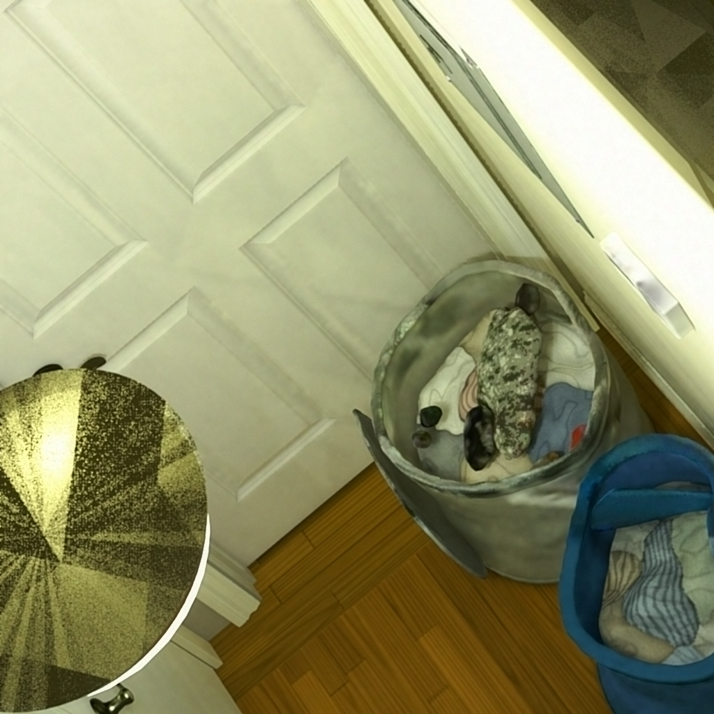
Taking depth into account, what's the distance between the spot at x=498, y=531 and the spot at x=575, y=615? Answer in a sentence.
Measured in 3D, the distance from the spot at x=498, y=531 to the spot at x=575, y=615 is 0.41 m.

For this image, determine the depth of the spot at x=151, y=217. Answer in a sentence.
The estimated depth of the spot at x=151, y=217 from the camera is 3.75 m.

does the spot at x=163, y=160 sit closer to the lens than the spot at x=464, y=323 does
Yes

Is the spot at x=498, y=531 at less than 10 m from the camera?
Yes

Say the depth of the spot at x=575, y=615. Answer in a sentence.
The camera sees the spot at x=575, y=615 at a depth of 3.81 m.

How distant is the spot at x=395, y=94 from the spot at x=464, y=323? Answer in a sentence.
Going straight from the spot at x=464, y=323 to the spot at x=395, y=94 covers 0.71 m.

What's the depth to the spot at x=395, y=94? Answer in a sentence.
The camera sees the spot at x=395, y=94 at a depth of 3.72 m.

